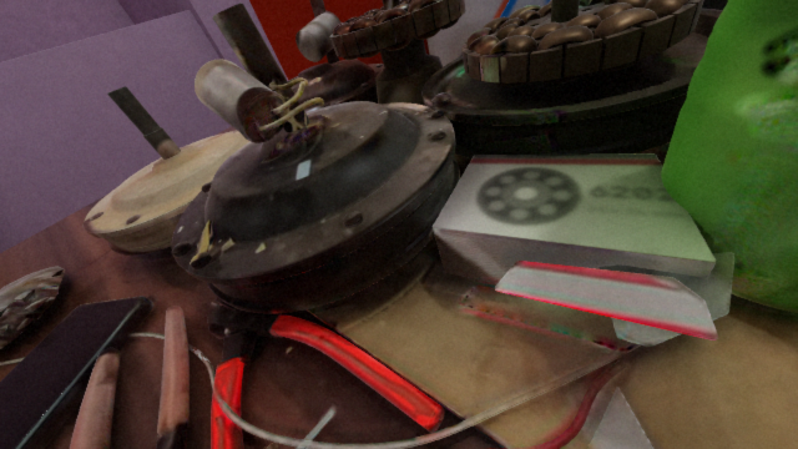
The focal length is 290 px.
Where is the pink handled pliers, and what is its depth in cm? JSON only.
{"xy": [170, 405], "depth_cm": 13.3}
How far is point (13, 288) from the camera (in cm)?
24.2
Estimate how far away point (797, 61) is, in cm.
7.0
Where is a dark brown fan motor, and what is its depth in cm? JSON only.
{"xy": [322, 176], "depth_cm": 13.9}
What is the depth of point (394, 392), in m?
0.115
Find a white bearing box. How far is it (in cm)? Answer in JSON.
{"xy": [666, 284], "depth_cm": 8.1}
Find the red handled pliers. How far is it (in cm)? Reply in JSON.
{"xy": [230, 327], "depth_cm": 16.8}
